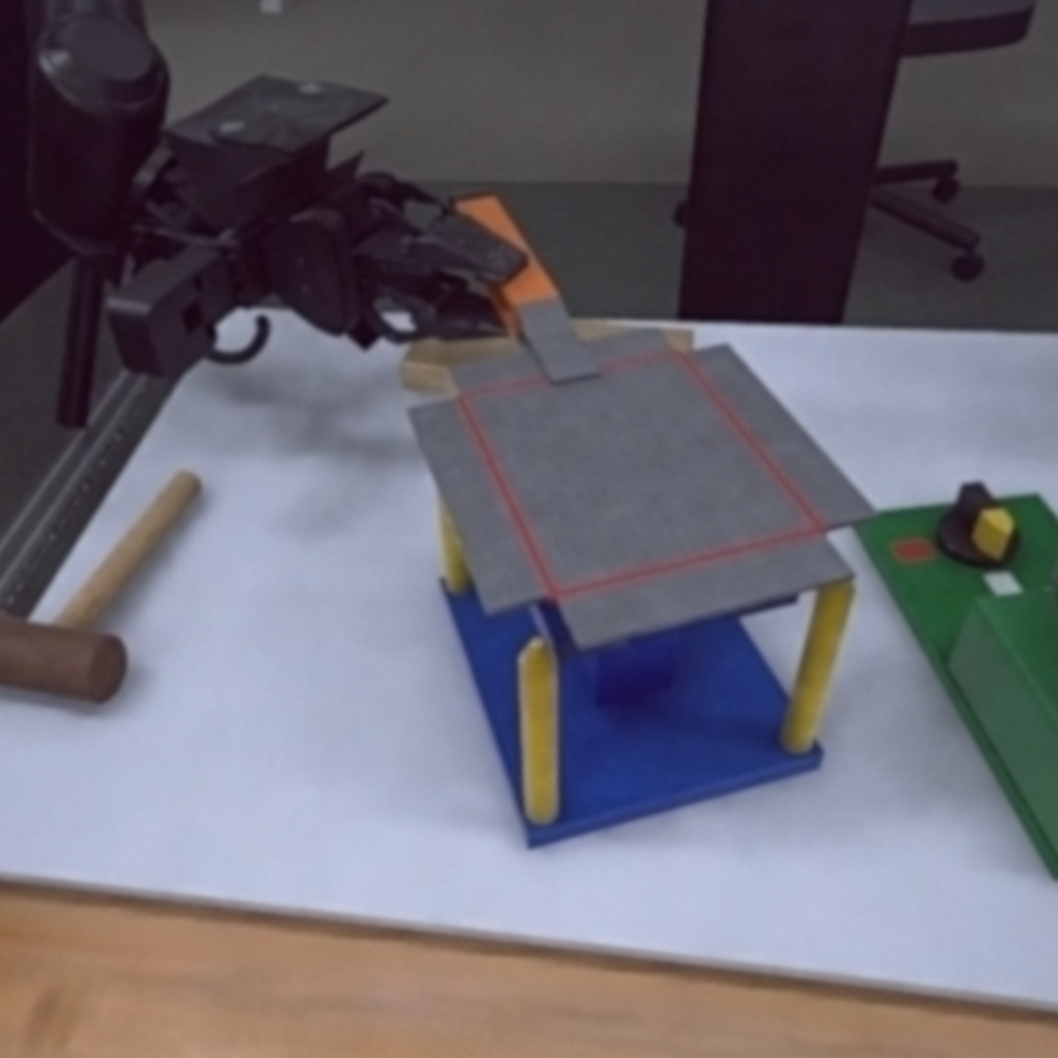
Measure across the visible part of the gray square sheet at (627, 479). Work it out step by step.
Physical size ≈ 15.9 cm
Endpoints: (452, 524), (808, 433)
Size in the image = √((808 − 452)² + (524 − 433)²) = 367 px
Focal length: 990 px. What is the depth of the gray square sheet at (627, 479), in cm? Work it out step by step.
Depth = focal length × physical size / size in the image = 990 × 15.9 / 367 = 42.9 cm
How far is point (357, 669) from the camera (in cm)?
52.8
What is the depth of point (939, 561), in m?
0.550
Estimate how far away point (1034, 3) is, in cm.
170.7
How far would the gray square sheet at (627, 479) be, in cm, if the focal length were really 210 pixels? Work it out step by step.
Depth = focal length × physical size / size in the image = 210 × 15.9 / 367 = 9.1 cm
